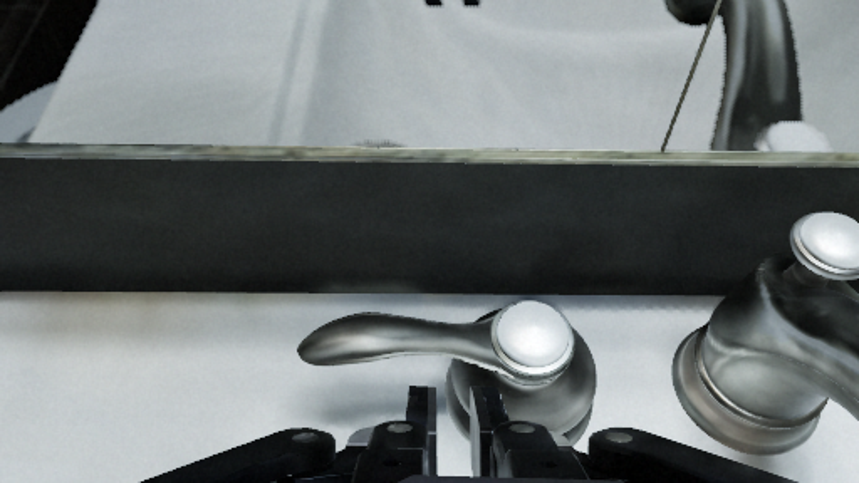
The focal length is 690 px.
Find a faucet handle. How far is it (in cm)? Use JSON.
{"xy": [507, 347], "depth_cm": 25.6}
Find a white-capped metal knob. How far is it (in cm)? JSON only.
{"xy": [829, 254], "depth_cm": 22.8}
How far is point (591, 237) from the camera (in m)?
0.302
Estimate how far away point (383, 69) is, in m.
0.208
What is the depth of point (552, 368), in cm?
25.5
